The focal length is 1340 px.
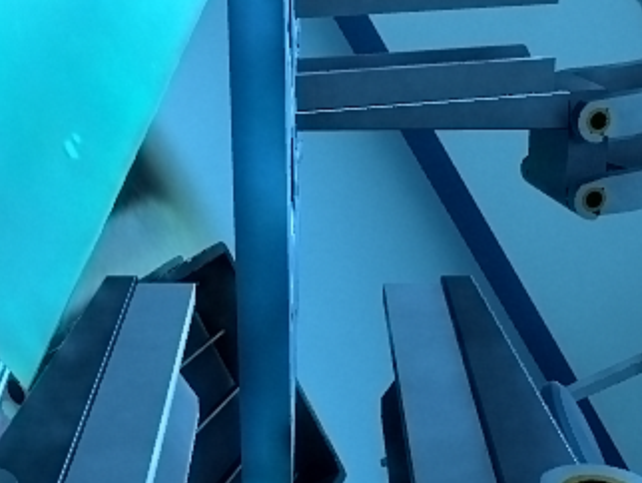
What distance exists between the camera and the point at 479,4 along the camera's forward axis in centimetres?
29.5

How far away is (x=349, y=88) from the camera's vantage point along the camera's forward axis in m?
0.293

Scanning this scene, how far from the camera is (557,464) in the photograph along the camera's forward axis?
12.5 centimetres

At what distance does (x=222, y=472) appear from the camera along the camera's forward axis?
5.952 ft

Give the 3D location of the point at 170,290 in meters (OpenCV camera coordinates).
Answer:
(-0.019, 0.006, 0.174)

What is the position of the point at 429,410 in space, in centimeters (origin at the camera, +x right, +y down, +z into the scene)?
(1.1, 1.7, 13.8)

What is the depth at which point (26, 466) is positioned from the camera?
4.89 inches

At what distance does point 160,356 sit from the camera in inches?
5.99

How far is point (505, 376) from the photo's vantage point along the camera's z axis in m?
0.145

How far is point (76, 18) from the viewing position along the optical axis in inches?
23.84

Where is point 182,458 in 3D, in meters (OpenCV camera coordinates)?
(-0.017, 0.026, 0.163)

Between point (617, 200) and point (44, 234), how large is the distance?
0.776 feet

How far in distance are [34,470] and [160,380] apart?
0.081 ft

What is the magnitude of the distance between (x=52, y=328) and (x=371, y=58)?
0.190 m

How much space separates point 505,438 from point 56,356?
5.2 cm

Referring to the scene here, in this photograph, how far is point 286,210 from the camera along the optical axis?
201 mm
